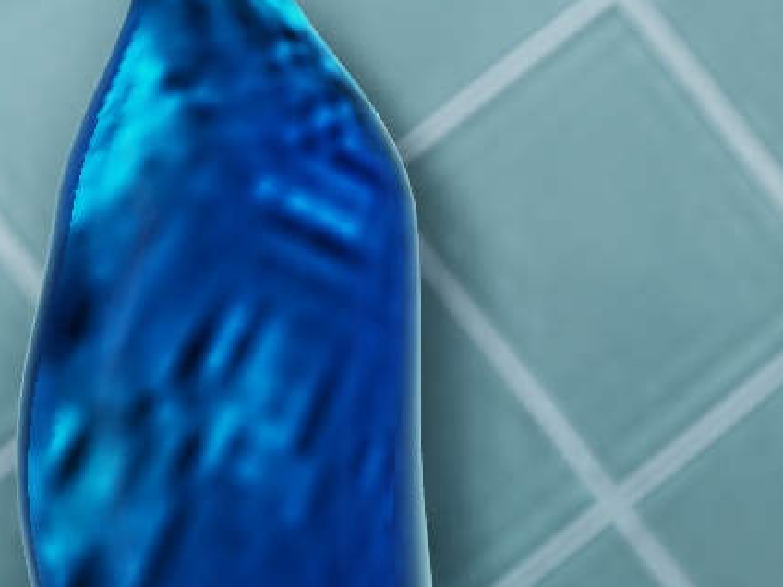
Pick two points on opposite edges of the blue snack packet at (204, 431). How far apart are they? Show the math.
True size ≈ 3.7 cm
Opposite edges: (16, 439), (420, 423)
Size in pixels = √((420 - 16)² + (439 - 423)²) = 404 px
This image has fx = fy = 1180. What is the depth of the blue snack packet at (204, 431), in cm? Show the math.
Depth = focal length · true size / size in pixels = 1180 · 3.7 / 404 = 10.8 cm
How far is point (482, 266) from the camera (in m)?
0.140
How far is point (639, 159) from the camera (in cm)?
14.1
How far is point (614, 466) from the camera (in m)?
0.138
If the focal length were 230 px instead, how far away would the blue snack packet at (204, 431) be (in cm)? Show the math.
Depth = focal length · true size / size in pixels = 230 · 3.7 / 404 = 2.1 cm
